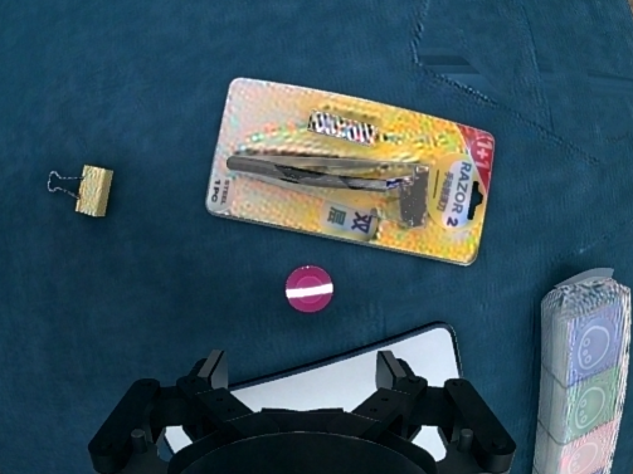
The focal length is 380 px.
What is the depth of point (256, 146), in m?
0.236
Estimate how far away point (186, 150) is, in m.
0.240
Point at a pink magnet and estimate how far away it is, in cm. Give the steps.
Pixel: (317, 286)
Endpoints: (293, 305), (325, 272)
Apparent span = √((325 − 293)² + (305 − 272)²) = 46 px
Real span ≈ 3.0 cm
Distance from the camera = focal length × real span / apparent span = 380 × 3.0 / 46 = 24.8 cm
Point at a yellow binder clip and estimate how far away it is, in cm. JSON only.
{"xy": [91, 187], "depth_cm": 22.9}
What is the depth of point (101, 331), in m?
0.249
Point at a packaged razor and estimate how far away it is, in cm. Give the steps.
Pixel: (276, 135)
Endpoints: (338, 240), (366, 99)
Apparent span = √((366 − 338)² + (240 − 99)²) = 144 px
Real span ≈ 9.3 cm
Distance from the camera = focal length × real span / apparent span = 380 × 9.3 / 144 = 24.5 cm
